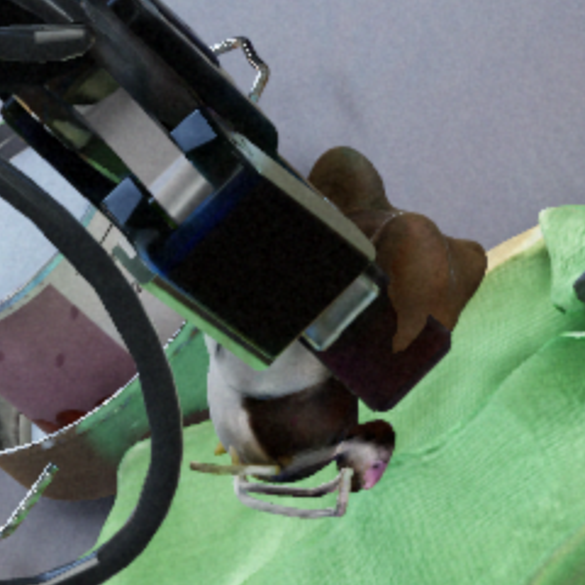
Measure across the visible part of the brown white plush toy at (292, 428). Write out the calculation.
Actual span ≈ 3.7 cm
Edges: (212, 419), (394, 440)
Span in pixels = √((394 - 212)² + (440 - 419)²) = 183 px
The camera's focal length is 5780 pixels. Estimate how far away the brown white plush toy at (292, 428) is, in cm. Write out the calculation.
Distance = focal length · actual span / span in pixels = 5780 · 3.7 / 183 = 116.9 cm
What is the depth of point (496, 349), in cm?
125.0
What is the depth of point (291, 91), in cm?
137.4
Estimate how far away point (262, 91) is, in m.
1.338
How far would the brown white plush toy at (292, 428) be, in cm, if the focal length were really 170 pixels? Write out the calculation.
Distance = focal length · actual span / span in pixels = 170 · 3.7 / 183 = 3.4 cm
